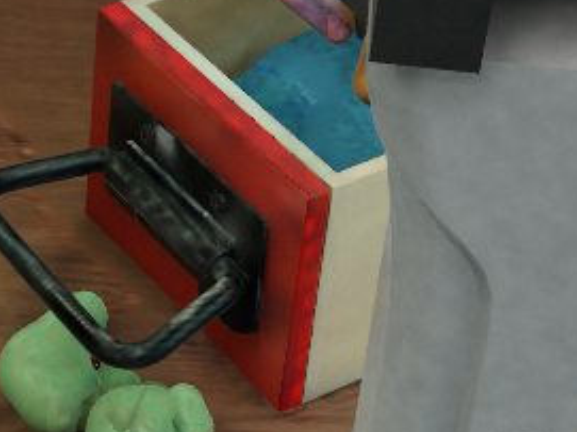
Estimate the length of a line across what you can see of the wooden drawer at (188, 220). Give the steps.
Actual size ≈ 12.4 cm
Opposite edges: (116, 2), (238, 369)
Apparent size = √((238 − 116)² + (369 − 2)²) = 387 px
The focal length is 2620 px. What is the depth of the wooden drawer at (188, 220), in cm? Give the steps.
Depth = focal length × actual size ÷ apparent size = 2620 × 12.4 ÷ 387 = 83.9 cm
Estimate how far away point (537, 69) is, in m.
0.35
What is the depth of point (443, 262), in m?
0.38
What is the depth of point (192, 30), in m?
0.86
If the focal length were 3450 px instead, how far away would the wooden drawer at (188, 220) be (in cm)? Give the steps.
Depth = focal length × actual size ÷ apparent size = 3450 × 12.4 ÷ 387 = 110.5 cm
